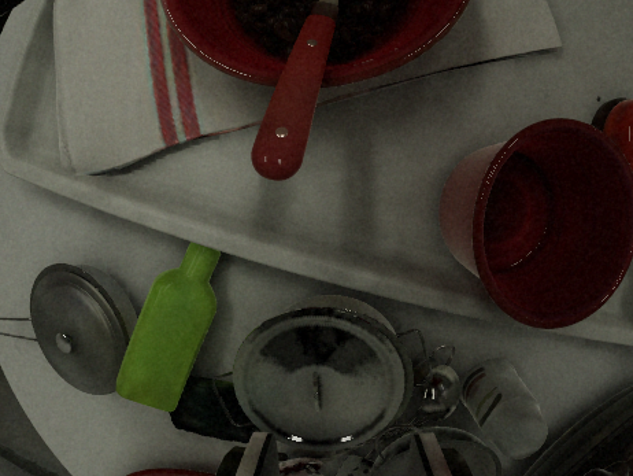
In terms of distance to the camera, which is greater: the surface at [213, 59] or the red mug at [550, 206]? red mug at [550, 206]
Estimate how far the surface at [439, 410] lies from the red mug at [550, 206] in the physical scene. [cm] 14.9
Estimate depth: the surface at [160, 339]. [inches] 8.0
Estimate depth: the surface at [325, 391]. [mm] 194
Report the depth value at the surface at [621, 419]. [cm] 17.7
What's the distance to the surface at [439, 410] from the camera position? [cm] 20.9
